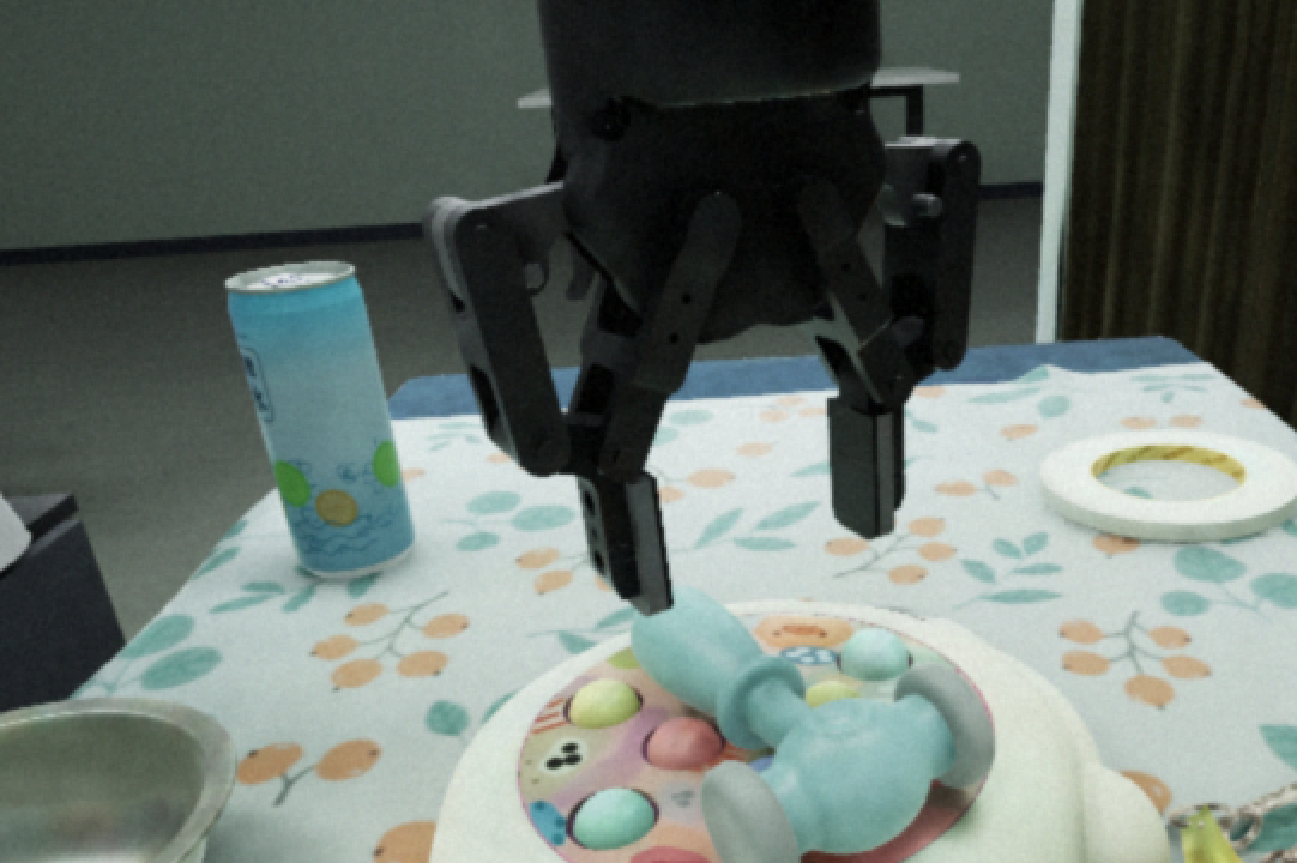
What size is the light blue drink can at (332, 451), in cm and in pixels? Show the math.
True span ≈ 14.9 cm
Endpoints: (286, 266), (363, 574)
Span in pixels = √((363 - 286)² + (574 - 266)²) = 317 px
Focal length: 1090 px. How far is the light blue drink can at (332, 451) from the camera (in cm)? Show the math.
Depth = focal length · true span / span in pixels = 1090 · 14.9 / 317 = 51.2 cm
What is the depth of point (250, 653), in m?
0.469
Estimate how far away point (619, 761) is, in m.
0.316
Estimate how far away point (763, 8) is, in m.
0.210
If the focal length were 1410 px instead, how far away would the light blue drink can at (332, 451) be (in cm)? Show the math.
Depth = focal length · true span / span in pixels = 1410 · 14.9 / 317 = 66.3 cm
